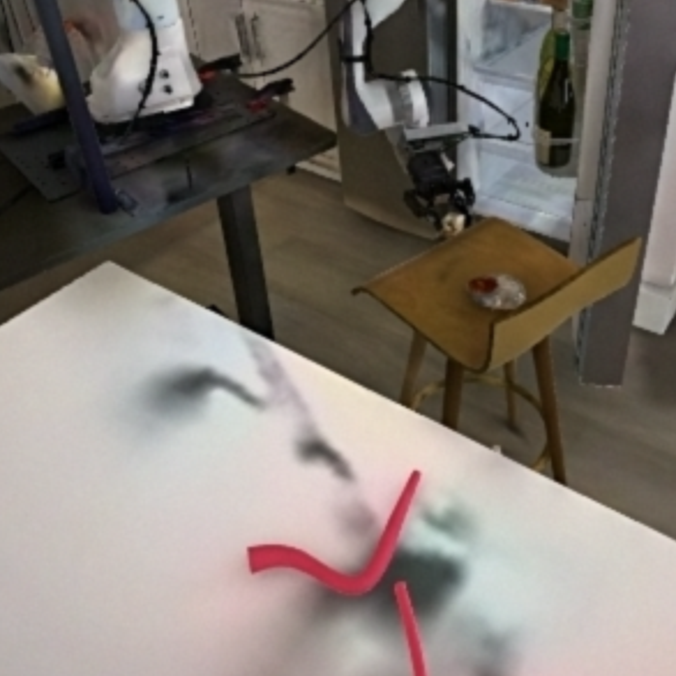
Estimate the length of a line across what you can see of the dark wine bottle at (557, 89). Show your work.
Real span ≈ 21.4 cm
Edge pixels: (557, 32), (557, 138)
Apparent span = 138 - 32 = 106 px
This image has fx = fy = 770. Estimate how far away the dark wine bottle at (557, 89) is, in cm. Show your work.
Distance from the camera = focal length · real span / apparent span = 770 · 21.4 / 106 = 155.5 cm
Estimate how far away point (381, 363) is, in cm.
211.2
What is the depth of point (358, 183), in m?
2.586
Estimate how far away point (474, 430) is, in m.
1.901
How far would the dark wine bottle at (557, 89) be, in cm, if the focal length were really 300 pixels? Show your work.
Distance from the camera = focal length · real span / apparent span = 300 · 21.4 / 106 = 60.6 cm
